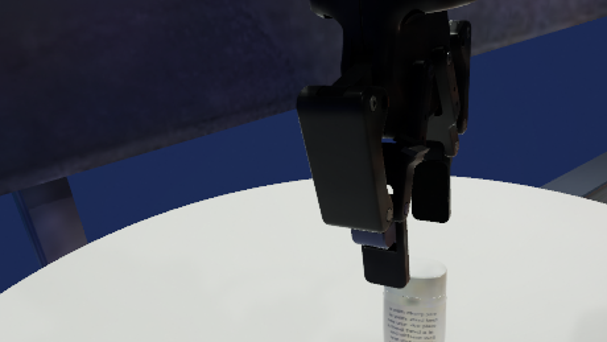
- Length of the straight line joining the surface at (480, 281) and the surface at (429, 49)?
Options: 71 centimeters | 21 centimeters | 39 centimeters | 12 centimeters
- 39 centimeters
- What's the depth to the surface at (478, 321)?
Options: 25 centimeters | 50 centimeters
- 50 centimeters
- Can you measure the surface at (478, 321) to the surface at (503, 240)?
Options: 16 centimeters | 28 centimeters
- 16 centimeters
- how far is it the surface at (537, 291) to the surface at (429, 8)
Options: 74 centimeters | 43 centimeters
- 43 centimeters
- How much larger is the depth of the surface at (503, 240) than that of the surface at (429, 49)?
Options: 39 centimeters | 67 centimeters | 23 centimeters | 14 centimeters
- 39 centimeters
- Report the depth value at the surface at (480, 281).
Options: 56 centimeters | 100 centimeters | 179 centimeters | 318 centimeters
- 56 centimeters
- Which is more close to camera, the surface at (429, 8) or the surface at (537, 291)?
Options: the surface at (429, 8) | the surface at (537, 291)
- the surface at (429, 8)
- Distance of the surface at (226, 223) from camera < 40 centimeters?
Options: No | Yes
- No
